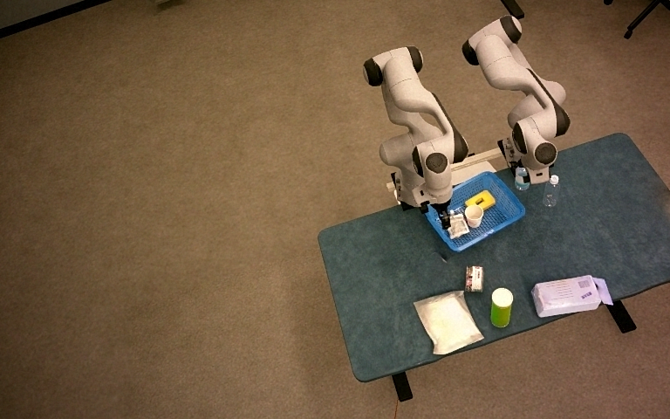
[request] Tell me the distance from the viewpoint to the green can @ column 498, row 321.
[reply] Around 2.01 m
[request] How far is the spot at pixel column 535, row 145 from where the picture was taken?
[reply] Around 1.78 m
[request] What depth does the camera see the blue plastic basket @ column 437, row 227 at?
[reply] Around 2.21 m
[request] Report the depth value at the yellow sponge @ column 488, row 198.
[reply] Around 2.32 m
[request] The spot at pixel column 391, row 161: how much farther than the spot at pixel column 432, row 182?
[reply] Around 0.38 m
